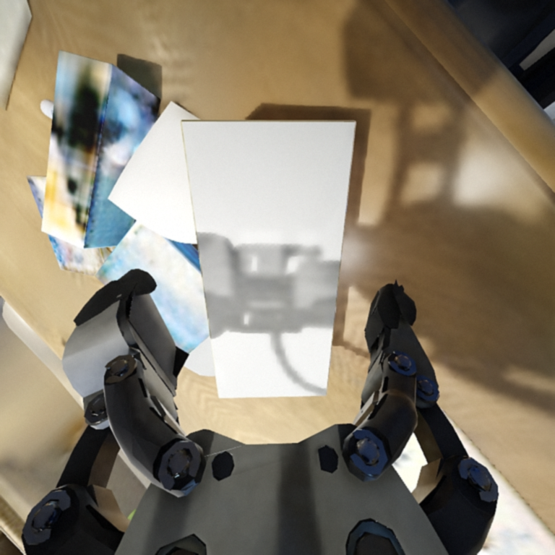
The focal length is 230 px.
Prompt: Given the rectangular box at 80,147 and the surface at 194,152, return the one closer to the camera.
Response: The surface at 194,152 is nearer.

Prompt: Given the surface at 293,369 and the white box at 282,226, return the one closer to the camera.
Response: The white box at 282,226 is nearer.

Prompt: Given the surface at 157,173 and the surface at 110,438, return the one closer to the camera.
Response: The surface at 110,438 is nearer.

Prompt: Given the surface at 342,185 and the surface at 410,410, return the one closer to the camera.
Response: The surface at 410,410 is nearer.

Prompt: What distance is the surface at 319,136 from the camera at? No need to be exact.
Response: I'd say 4 inches.

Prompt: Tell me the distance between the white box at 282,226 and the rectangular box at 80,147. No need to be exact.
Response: The distance is about 6 inches.

